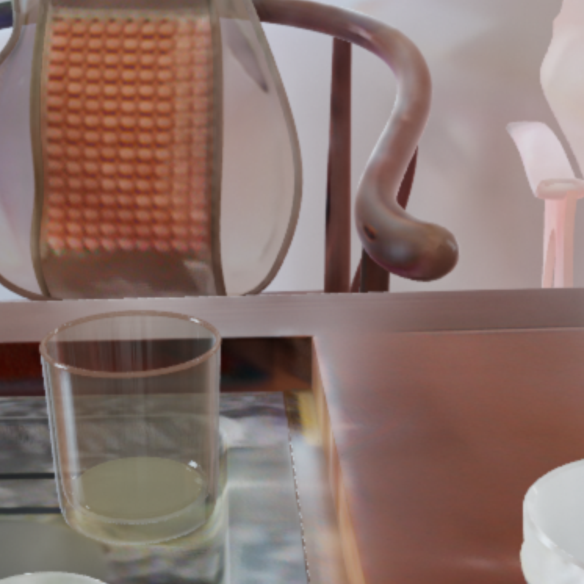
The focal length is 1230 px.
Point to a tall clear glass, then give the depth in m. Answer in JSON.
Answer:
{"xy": [100, 403], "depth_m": 0.502}

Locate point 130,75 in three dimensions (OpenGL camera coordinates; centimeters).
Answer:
(-19.1, 25.5, -146.7)

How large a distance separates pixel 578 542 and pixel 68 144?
1.18m

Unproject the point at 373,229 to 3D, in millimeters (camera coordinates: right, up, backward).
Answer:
(67, 52, -1048)

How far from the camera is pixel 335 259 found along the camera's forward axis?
5.083 ft

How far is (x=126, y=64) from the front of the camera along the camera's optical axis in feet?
4.82

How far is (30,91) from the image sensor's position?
1449 mm

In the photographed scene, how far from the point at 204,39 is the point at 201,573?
1.06 meters

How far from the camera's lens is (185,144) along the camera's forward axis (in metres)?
1.47

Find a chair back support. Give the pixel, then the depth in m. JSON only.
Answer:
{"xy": [58, 162], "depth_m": 1.455}

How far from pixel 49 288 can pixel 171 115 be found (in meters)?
0.27

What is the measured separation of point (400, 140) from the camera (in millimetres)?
1185

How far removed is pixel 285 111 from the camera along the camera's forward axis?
1.45m

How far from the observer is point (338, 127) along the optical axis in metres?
1.50

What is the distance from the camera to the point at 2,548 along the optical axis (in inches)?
20.58
